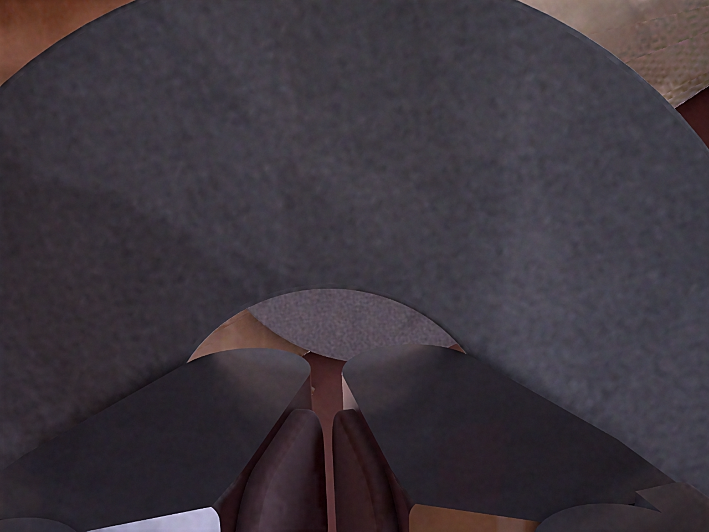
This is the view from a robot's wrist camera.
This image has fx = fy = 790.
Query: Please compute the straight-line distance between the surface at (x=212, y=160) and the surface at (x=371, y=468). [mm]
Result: 51
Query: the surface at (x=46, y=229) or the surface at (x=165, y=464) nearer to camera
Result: surface at (x=165, y=464)
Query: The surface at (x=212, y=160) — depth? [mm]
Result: 116
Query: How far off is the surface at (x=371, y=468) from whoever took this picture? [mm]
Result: 93
